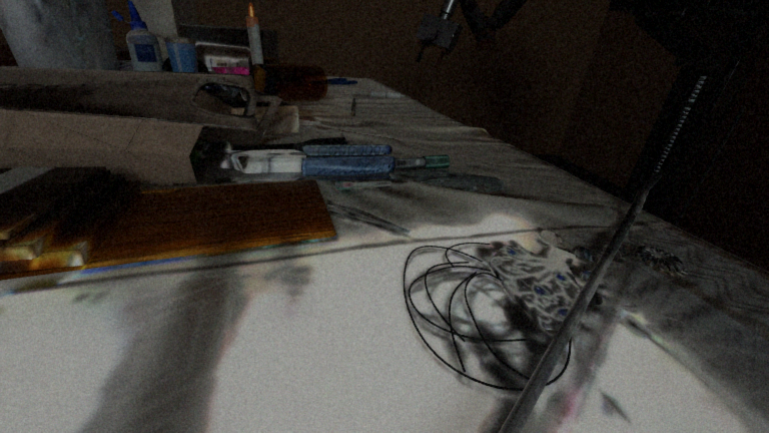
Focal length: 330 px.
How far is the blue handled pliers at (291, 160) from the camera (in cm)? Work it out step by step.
True span ~ 19.5 cm
Edges: (219, 160), (395, 160)
Apparent span = 395 - 219 = 176 px
Distance = focal length * true span / apparent span = 330 * 19.5 / 176 = 36.6 cm
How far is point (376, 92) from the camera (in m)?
0.85
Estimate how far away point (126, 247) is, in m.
0.23
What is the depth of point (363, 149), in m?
0.41
